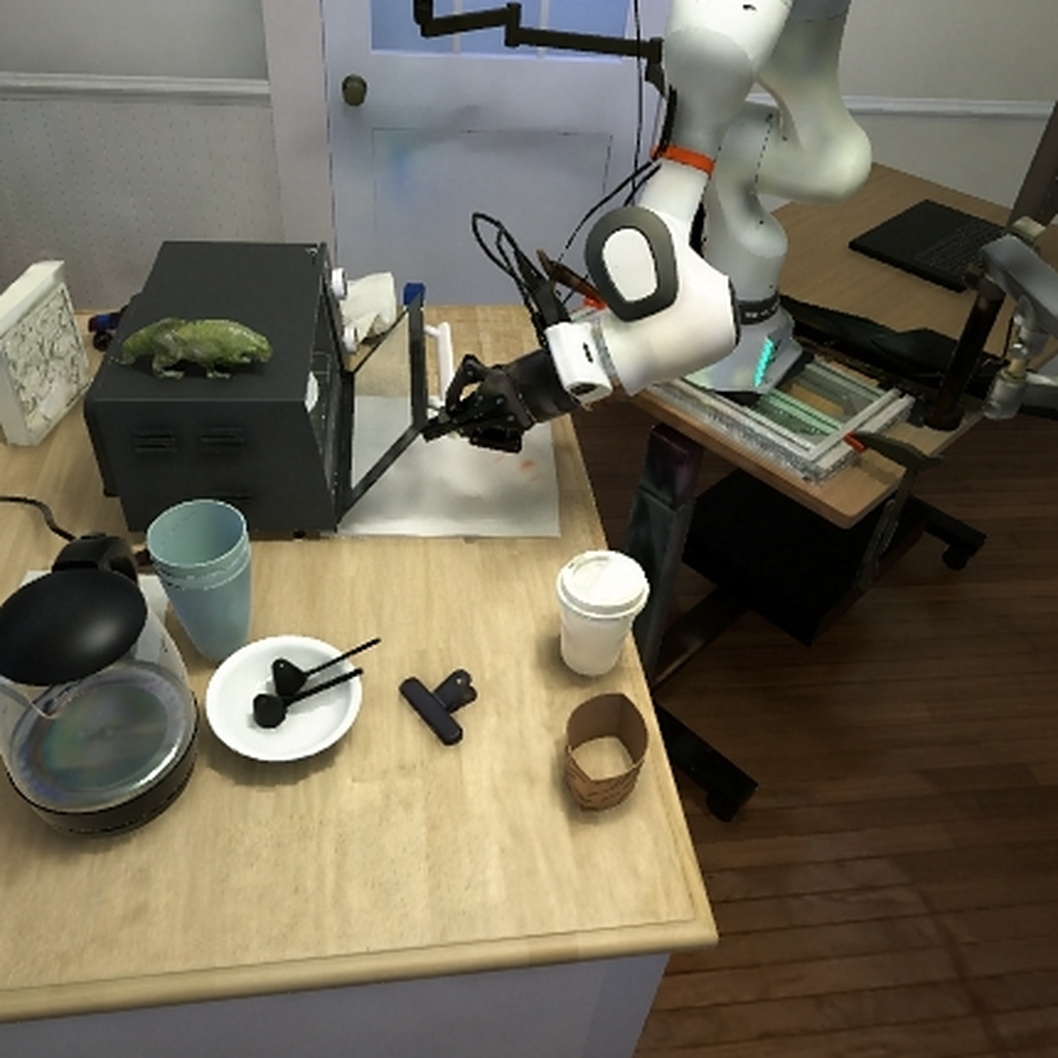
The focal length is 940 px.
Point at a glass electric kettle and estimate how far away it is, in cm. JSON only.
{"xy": [89, 700], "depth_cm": 71.2}
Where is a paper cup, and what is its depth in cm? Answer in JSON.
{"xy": [581, 658], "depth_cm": 95.5}
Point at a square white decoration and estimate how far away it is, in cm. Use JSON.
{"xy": [40, 360], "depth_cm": 118.4}
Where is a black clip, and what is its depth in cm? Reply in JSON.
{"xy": [441, 697], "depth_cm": 92.2}
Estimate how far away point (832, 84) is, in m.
1.13
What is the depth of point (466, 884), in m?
0.80
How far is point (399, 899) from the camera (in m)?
0.79
